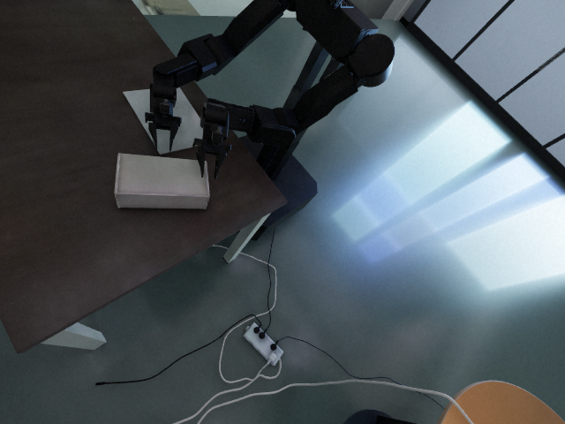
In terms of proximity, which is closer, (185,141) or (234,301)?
(185,141)

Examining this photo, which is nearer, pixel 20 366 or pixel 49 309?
pixel 49 309

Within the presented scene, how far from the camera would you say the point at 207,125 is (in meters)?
0.732

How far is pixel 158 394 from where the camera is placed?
3.781 feet

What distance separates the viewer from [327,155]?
2392 mm

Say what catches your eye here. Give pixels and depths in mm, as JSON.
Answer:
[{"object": "white drawer box", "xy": [184, 177], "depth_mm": 787}, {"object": "white power strip", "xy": [269, 350], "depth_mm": 1390}]

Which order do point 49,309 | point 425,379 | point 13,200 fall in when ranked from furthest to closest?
point 425,379, point 13,200, point 49,309

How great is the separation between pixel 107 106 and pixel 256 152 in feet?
3.126

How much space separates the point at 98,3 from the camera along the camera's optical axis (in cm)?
109.3

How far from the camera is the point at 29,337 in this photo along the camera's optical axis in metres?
0.544

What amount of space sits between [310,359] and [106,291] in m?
1.212

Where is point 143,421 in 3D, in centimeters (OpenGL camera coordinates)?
(-58.4, -88.1, -109.3)

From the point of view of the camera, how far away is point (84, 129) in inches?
31.79

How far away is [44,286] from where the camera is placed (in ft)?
1.944

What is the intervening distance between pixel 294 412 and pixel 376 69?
1.559 meters

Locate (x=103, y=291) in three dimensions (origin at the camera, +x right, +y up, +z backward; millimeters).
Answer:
(-435, -194, -631)

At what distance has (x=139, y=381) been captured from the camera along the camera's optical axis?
1.143m

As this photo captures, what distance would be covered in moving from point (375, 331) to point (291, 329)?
1.988 ft
